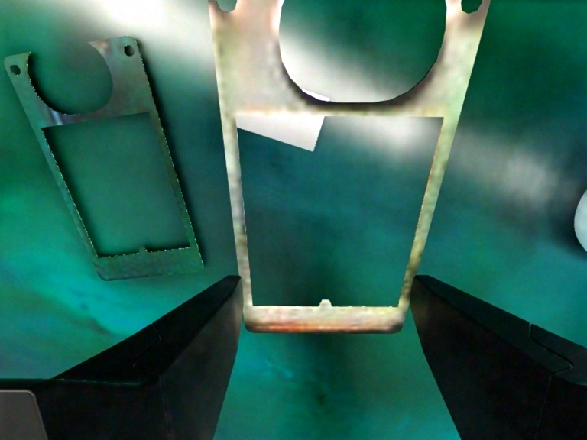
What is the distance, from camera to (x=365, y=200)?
0.153m

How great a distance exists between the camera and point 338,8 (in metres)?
0.123

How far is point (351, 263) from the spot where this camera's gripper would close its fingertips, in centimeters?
6.1

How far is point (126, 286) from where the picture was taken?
177 millimetres

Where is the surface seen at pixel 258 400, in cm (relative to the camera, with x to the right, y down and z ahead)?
(-1.9, 10.1, 20.8)

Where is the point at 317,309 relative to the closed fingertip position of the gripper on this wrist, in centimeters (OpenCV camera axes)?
(-0.1, 0.6, 0.4)

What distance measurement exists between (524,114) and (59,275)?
0.686 feet

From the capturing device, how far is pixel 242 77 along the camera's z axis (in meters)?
0.073

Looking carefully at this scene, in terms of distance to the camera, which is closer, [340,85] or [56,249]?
[340,85]

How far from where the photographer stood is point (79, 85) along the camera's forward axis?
0.137m

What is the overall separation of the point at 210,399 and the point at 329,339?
116 millimetres

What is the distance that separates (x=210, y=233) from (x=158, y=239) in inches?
0.94

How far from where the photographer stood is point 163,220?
0.527 ft

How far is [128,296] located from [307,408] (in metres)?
0.116

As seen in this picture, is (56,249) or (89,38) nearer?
(89,38)

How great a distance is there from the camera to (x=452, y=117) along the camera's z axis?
7.7 centimetres

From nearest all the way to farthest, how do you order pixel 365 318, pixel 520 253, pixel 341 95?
pixel 365 318
pixel 341 95
pixel 520 253

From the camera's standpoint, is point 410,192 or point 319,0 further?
point 410,192

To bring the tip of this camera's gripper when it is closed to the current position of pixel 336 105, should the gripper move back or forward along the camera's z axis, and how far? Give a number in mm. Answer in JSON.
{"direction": "back", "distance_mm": 32}

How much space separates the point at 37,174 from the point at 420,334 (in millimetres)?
157

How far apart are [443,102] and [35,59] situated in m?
0.141

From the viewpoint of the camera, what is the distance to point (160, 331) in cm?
6.9

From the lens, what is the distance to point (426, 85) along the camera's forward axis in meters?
0.074

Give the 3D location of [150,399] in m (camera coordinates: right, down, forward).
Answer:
(-0.020, 0.026, 0.053)

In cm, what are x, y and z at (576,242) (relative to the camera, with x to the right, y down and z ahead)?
(11.9, 1.0, 15.7)

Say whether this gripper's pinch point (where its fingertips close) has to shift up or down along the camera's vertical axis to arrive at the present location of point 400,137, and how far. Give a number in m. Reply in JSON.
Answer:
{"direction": "up", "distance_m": 0.052}

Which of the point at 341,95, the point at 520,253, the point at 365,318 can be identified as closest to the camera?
the point at 365,318
